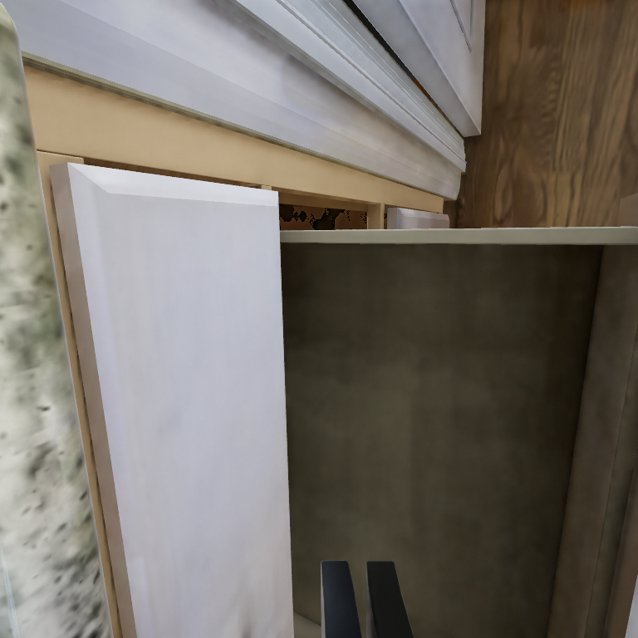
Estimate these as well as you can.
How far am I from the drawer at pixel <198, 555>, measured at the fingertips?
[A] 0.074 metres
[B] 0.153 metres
[B] 0.153 metres
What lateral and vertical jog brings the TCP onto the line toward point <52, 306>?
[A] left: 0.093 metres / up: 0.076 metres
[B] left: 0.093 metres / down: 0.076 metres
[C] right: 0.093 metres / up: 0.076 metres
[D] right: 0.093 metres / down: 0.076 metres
[A] left: 0.093 metres / up: 0.076 metres
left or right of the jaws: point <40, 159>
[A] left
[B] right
[A] left
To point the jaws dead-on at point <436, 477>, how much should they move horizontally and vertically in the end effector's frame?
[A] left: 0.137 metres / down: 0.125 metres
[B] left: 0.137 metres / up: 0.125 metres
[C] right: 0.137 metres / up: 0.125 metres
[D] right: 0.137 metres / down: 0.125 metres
[D] right: 0.137 metres / down: 0.125 metres
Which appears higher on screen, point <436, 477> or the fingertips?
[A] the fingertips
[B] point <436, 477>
[B] point <436, 477>
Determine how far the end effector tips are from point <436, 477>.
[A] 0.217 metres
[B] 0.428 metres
[B] 0.428 metres
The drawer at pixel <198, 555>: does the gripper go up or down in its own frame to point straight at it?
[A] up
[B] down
[B] down
